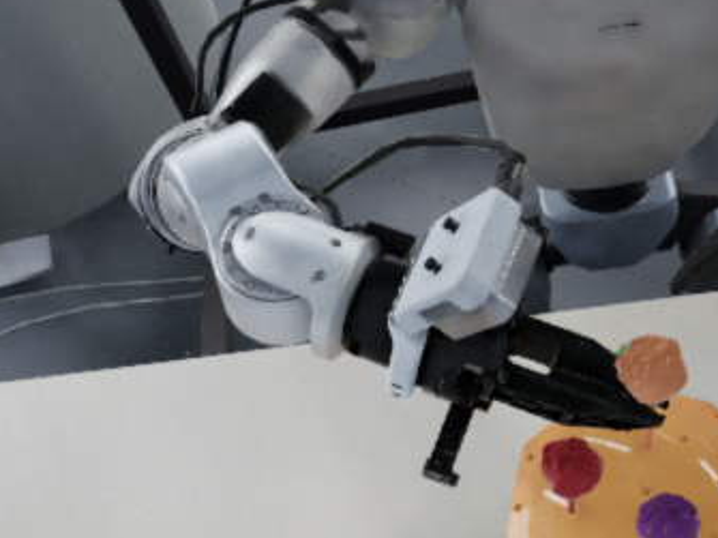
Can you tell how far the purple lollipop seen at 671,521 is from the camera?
16.0 inches.
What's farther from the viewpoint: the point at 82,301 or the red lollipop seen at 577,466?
The point at 82,301.
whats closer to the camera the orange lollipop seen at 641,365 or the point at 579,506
The orange lollipop seen at 641,365.
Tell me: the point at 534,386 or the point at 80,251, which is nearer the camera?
The point at 534,386.
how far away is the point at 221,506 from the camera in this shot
30.6 inches.
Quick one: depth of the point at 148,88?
80.8 inches.
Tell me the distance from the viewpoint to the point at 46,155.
77.3 inches.
